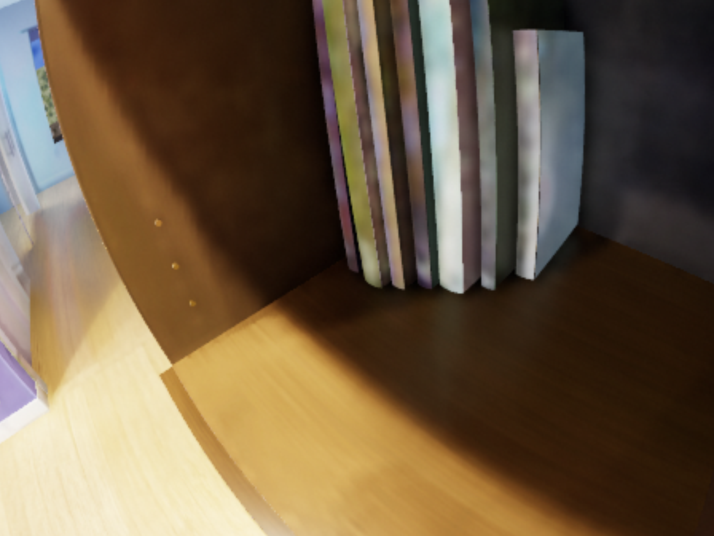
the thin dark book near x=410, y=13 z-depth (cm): 18
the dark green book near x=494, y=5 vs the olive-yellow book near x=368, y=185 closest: dark green book
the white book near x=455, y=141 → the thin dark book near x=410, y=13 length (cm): 8
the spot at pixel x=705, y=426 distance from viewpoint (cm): 15
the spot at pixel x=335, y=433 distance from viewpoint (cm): 21
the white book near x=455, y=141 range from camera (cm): 22
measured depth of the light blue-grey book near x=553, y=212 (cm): 27
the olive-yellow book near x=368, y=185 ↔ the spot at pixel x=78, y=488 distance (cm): 174
